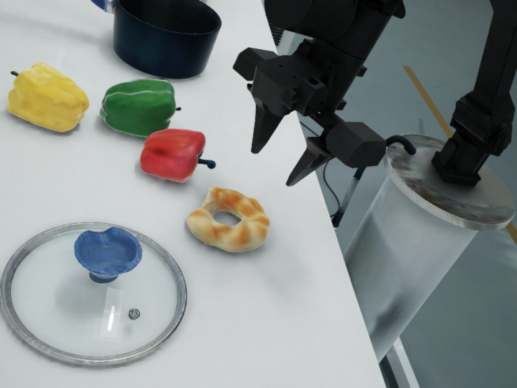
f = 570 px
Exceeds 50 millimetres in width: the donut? yes
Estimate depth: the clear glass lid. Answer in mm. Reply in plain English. Looks like 510 millimetres.
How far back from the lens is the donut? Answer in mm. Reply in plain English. I'd estimate 684 millimetres.
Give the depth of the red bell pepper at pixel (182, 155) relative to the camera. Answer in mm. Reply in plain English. The depth is 672 millimetres.
